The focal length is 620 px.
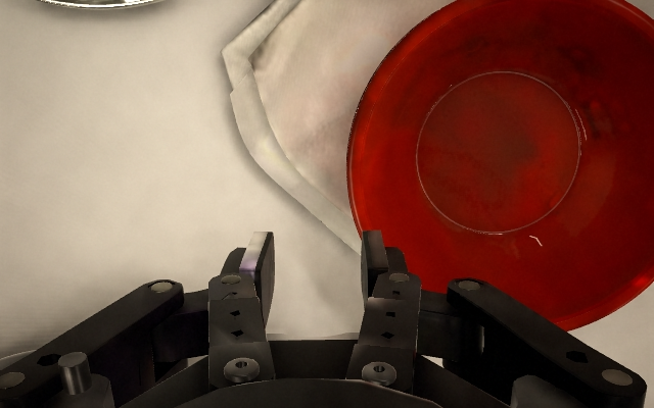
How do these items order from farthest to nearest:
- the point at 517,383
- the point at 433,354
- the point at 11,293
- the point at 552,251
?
the point at 11,293 > the point at 552,251 > the point at 433,354 > the point at 517,383

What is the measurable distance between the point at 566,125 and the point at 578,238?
5.9 centimetres

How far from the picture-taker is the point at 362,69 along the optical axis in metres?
0.319

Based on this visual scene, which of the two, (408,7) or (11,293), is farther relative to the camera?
(11,293)

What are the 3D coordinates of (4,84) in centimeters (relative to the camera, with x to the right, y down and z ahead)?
(-17.7, -6.6, 33.9)

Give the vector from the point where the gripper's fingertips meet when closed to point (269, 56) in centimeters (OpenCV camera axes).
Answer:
(-2.6, -9.1, 9.4)

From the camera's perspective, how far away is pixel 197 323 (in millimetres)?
162

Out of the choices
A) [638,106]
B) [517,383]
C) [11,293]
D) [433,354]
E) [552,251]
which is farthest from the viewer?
[11,293]

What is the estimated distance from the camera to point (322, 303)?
364 mm

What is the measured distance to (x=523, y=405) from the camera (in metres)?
0.122

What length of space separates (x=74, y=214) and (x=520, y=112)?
255 mm

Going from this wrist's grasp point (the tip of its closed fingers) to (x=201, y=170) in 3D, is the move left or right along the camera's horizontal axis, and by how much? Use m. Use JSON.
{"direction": "left", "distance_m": 0.068}

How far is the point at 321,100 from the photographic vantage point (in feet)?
1.040

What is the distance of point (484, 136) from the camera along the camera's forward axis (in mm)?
324

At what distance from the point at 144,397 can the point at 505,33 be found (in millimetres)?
245

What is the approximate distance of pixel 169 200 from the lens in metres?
0.352

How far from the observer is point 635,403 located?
0.117 meters

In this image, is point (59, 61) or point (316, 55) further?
point (59, 61)

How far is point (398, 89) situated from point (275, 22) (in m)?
0.075

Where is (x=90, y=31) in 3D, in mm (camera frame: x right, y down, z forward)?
(-128, -93, 332)

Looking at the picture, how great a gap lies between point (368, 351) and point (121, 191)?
26.4cm

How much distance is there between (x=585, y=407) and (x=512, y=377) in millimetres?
23

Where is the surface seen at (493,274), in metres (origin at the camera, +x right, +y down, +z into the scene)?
(0.087, 0.037, 0.323)

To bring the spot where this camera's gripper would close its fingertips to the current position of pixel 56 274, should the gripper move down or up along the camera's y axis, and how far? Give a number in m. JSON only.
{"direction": "down", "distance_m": 0.024}

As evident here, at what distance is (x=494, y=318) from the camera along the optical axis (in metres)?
0.145

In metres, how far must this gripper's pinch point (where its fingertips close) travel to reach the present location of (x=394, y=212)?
0.107

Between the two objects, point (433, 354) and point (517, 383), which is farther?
point (433, 354)
